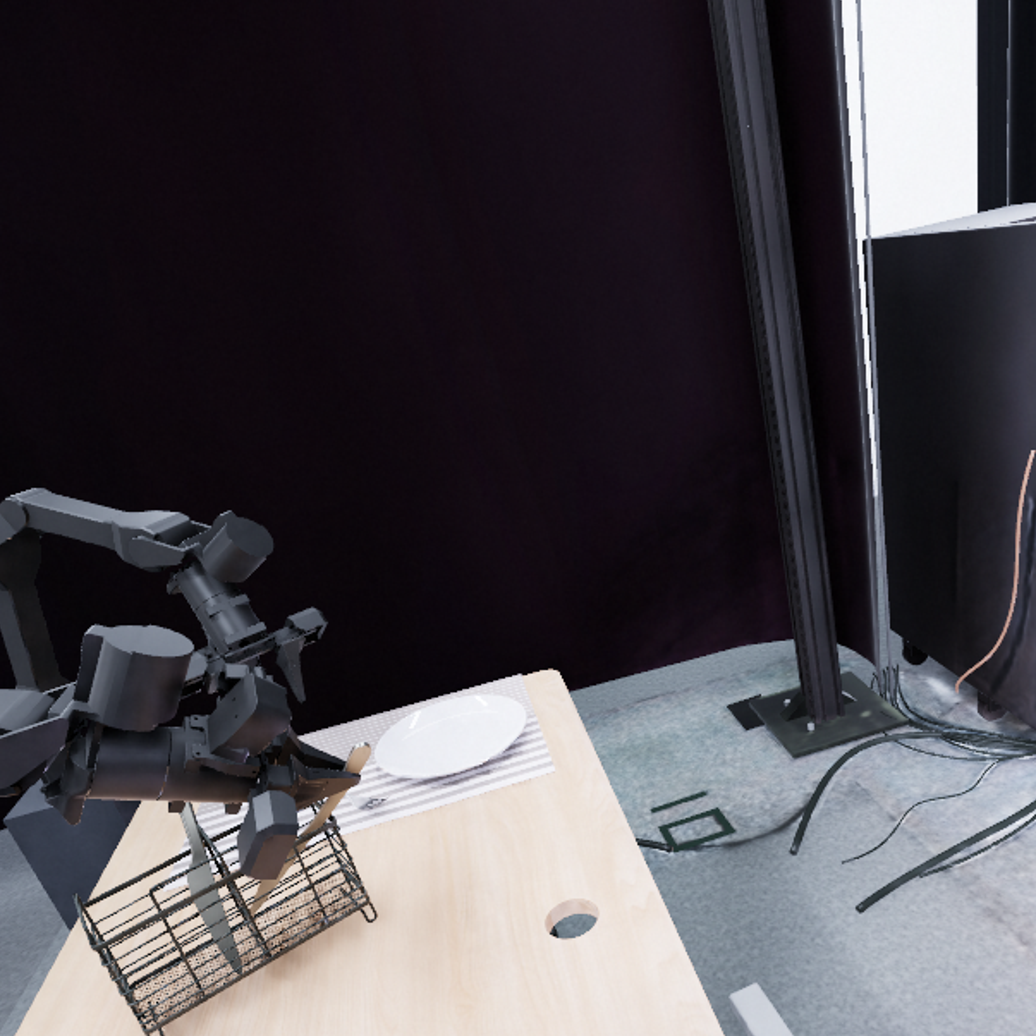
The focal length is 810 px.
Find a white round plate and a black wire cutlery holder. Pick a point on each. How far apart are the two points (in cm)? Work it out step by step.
White round plate: pixel (475, 736), depth: about 108.5 cm
Black wire cutlery holder: pixel (127, 988), depth: about 70.6 cm
Gap across the image: about 29.1 cm
Depth gap = 108.5 - 70.6 = 37.9 cm
Distance = sqrt(gap across the image^2 + depth gap^2) = sqrt(29.1^2 + 37.9^2) = 47.8 cm
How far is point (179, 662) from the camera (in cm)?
58.2
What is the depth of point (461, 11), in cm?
152.9
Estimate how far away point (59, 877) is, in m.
1.178
